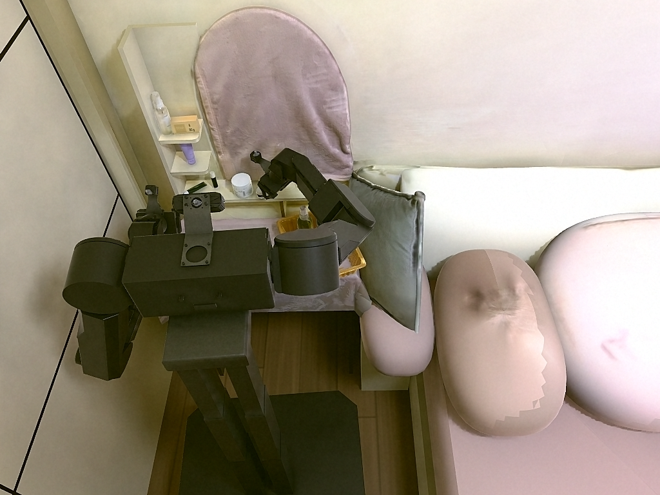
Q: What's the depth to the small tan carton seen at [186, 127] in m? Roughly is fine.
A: Close to 1.6 m.
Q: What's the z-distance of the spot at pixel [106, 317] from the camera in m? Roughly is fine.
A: Around 1.1 m.
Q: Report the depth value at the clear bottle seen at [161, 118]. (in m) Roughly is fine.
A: 1.5 m.
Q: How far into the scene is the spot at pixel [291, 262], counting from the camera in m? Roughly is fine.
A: Roughly 1.0 m.
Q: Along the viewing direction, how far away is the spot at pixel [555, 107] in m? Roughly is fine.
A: About 1.6 m.
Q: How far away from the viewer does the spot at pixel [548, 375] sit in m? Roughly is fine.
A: Somewhere near 1.4 m.
